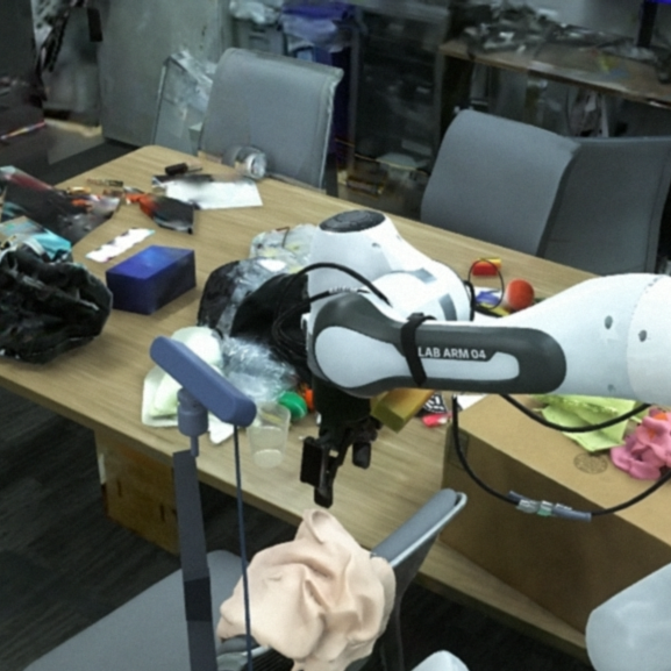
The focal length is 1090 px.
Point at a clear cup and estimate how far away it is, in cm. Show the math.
Location: (266, 449)
Endpoints: (261, 467), (271, 402)
Size in pixels = sqrt((271 - 261)^2 + (467 - 402)^2) = 66 px
Physical size: about 12.7 cm
Distance from the camera = focal length * physical size / size in pixels = 1090 * 12.7 / 66 = 209.7 cm
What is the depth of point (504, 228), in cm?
304.0
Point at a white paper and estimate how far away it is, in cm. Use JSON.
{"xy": [241, 200], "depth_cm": 316.1}
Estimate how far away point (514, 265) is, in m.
2.853
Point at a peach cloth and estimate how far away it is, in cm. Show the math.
Location: (298, 597)
Endpoints: (271, 547), (370, 653)
Size in pixels = sqrt((370 - 271)^2 + (653 - 547)^2) = 145 px
Physical size: about 17.6 cm
Distance from the camera = focal length * physical size / size in pixels = 1090 * 17.6 / 145 = 132.3 cm
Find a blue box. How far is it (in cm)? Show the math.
Location: (130, 293)
Endpoints: (138, 253), (166, 304)
Size in pixels = sqrt((166 - 138)^2 + (304 - 253)^2) = 58 px
Physical size: about 14.2 cm
Distance from the camera = focal length * physical size / size in pixels = 1090 * 14.2 / 58 = 266.9 cm
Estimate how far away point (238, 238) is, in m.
2.957
